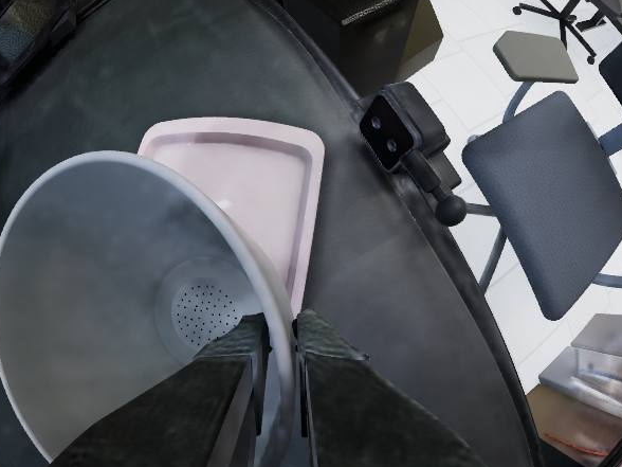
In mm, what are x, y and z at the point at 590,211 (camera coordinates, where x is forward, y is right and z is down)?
(492, 687, -49)

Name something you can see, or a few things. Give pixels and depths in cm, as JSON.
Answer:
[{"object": "office chair", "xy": [577, 196], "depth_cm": 50.0}]

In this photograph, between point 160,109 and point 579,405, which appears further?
point 579,405

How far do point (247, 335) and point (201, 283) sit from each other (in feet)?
0.373

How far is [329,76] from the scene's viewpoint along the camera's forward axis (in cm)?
21.6

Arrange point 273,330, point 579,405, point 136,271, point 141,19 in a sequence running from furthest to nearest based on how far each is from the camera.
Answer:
point 579,405, point 141,19, point 136,271, point 273,330

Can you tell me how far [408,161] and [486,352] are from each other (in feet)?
0.473

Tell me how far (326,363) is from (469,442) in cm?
21.3

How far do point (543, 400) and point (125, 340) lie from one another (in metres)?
1.245

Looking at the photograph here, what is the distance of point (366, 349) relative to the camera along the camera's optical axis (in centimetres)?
18.3

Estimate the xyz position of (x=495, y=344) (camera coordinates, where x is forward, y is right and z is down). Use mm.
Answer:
(178, 136, 82)

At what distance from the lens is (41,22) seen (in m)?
0.215

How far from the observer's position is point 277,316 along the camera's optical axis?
6.2cm

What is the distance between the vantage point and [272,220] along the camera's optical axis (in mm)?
197

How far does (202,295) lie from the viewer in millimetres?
167

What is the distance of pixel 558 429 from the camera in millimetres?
550

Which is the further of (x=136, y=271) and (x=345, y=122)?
(x=345, y=122)

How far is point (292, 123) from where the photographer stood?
210mm
